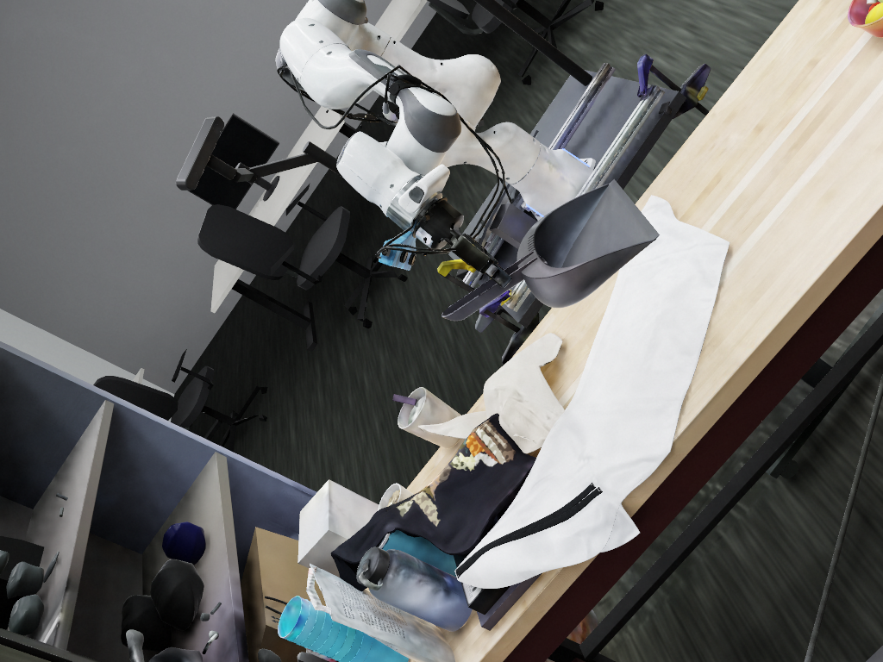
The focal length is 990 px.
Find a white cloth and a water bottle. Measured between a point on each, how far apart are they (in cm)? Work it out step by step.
White cloth: at (628, 444), depth ~ 161.2 cm
Water bottle: at (411, 581), depth ~ 170.1 cm
Offset in the image plane ~ 43.3 cm
Depth offset = 170.1 - 161.2 = 8.9 cm
Straight-line distance = sqrt(offset in the image plane**2 + depth offset**2) = sqrt(43.3**2 + 8.9**2) = 44.2 cm
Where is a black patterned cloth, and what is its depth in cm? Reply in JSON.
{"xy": [475, 483], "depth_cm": 179.6}
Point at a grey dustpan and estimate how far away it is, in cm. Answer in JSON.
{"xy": [554, 246], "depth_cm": 166.3}
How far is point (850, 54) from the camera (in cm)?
166.7
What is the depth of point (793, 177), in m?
1.628
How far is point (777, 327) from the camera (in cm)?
149.0
